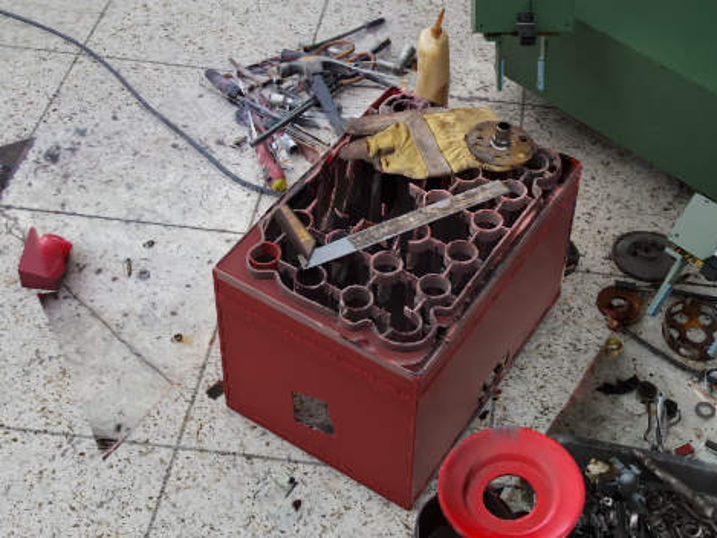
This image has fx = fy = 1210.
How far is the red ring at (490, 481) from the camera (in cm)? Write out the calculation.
True span ≈ 16.2 cm
Edges: (437, 481), (583, 481)
Apparent span = 583 - 437 = 146 px
Distance from the camera = focal length × true span / apparent span = 1210 × 16.2 / 146 = 134.3 cm
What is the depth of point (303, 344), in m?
1.424
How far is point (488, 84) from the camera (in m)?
2.193
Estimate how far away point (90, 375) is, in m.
1.633
